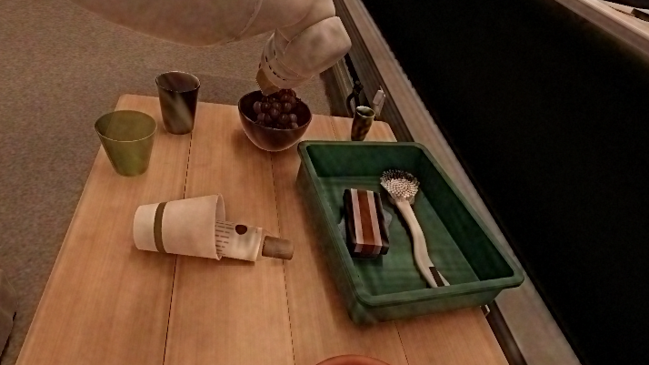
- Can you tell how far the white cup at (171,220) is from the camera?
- roughly 55.9 centimetres
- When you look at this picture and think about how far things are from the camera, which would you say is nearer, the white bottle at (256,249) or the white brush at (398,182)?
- the white bottle
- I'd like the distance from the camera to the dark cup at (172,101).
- roughly 75.3 centimetres
